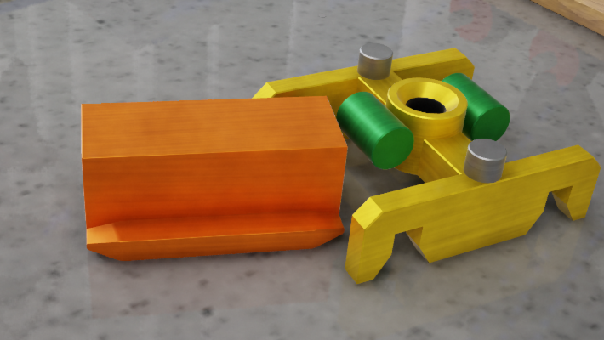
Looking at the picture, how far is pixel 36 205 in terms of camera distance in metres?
0.228

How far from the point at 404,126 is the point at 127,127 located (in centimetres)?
6.5

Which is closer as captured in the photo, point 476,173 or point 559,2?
point 476,173

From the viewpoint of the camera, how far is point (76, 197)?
0.759 ft

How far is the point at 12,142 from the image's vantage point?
24.9 centimetres

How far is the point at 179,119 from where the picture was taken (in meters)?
0.219

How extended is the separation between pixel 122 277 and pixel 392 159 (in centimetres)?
7.0

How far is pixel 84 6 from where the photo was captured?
0.318m

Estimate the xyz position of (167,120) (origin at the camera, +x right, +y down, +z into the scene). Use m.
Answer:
(-0.032, -0.012, 0.218)

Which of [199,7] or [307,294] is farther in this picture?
[199,7]

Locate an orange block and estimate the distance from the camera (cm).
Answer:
(224, 179), 21.4 cm

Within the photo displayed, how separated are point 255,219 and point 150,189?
0.026 metres

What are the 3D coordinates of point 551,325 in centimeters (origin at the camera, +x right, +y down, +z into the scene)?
(5.5, 3.4, 20.7)

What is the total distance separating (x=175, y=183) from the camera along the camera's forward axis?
0.695ft

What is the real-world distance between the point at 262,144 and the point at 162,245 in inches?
1.26

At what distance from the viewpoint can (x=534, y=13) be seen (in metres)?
0.342

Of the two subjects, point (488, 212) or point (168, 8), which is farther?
point (168, 8)

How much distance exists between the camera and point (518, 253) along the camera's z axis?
0.745ft
